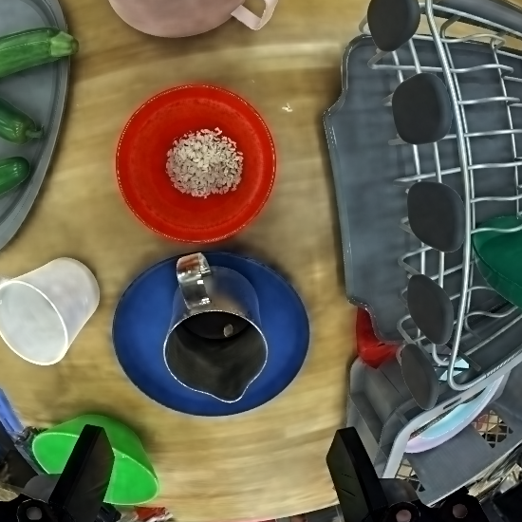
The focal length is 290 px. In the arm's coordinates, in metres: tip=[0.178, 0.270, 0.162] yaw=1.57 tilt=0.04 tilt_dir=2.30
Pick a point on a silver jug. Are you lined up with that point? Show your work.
Silver jug: pixel (224, 300)
Spot straight below the gripper: (215, 286)
Offset right in the image ≈ 0.006 m
Offset up in the image ≈ 0.017 m, after correcting for the viewing angle (in raw pixels, the point is below the landing spot)
Image right, in the arm's axes = (cos(yaw), sin(yaw)) = (cos(1.57), sin(1.57)) = (0.001, 1.000)
Image up, in the arm's axes = (-sin(yaw), cos(yaw)) = (-1.000, 0.001)
Move = offset right * image right + offset up * image up = 0.006 * (0.001, 1.000) + 0.017 * (-1.000, 0.001) = (-0.017, 0.006) m
Target = tip + move = (0.178, 0.270) + (-0.017, 0.006) = (0.161, 0.276) m
Distance to move = sqrt((-0.017)^2 + 0.006^2) = 0.018 m
Lined up (within 0.02 m)? 0.018 < 0.02, so yes
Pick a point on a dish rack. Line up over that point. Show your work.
Dish rack: pixel (444, 123)
Spot straight below the gripper: (215, 286)
Offset right in the image ≈ 0.111 m
Offset up in the image ≈ 0.127 m
Image right, in the arm's axes = (cos(yaw), sin(yaw)) = (cos(1.57), sin(1.57)) = (0.001, 1.000)
Image up, in the arm's axes = (-sin(yaw), cos(yaw)) = (-1.000, 0.001)
Move = offset right * image right + offset up * image up = 0.111 * (0.001, 1.000) + 0.127 * (-1.000, 0.001) = (-0.127, 0.111) m
Target = tip + move = (0.178, 0.270) + (-0.127, 0.111) = (0.051, 0.381) m
Distance to move = sqrt((-0.127)^2 + 0.111^2) = 0.169 m
Lined up before the move (within 0.02 m)? 0.169 >= 0.02, so no
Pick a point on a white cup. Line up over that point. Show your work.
White cup: pixel (40, 303)
Spot straight below the gripper: (215, 286)
Offset right in the image ≈ -0.170 m
Offset up in the image ≈ -0.019 m
Image right, in the arm's axes = (cos(yaw), sin(yaw)) = (cos(1.57), sin(1.57)) = (0.001, 1.000)
Image up, in the arm's axes = (-sin(yaw), cos(yaw)) = (-1.000, 0.001)
Move = offset right * image right + offset up * image up = -0.170 * (0.001, 1.000) + (-0.019) * (-1.000, 0.001) = (0.019, -0.170) m
Target = tip + move = (0.178, 0.270) + (0.019, -0.170) = (0.197, 0.100) m
Distance to move = sqrt(0.019^2 + (-0.170)^2) = 0.171 m
Lined up before the move (within 0.02 m)? 0.171 >= 0.02, so no
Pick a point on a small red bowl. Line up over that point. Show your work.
Small red bowl: pixel (149, 144)
Spot straight below the gripper: (215, 286)
Offset right in the image ≈ -0.051 m
Offset up in the image ≈ 0.122 m
Image right, in the arm's axes = (cos(yaw), sin(yaw)) = (cos(1.57), sin(1.57)) = (0.001, 1.000)
Image up, in the arm's axes = (-sin(yaw), cos(yaw)) = (-1.000, 0.001)
Move = offset right * image right + offset up * image up = -0.051 * (0.001, 1.000) + 0.122 * (-1.000, 0.001) = (-0.122, -0.051) m
Target = tip + move = (0.178, 0.270) + (-0.122, -0.051) = (0.056, 0.219) m
Distance to move = sqrt((-0.122)^2 + (-0.051)^2) = 0.132 m
Lined up before the move (within 0.02 m)? 0.132 >= 0.02, so no
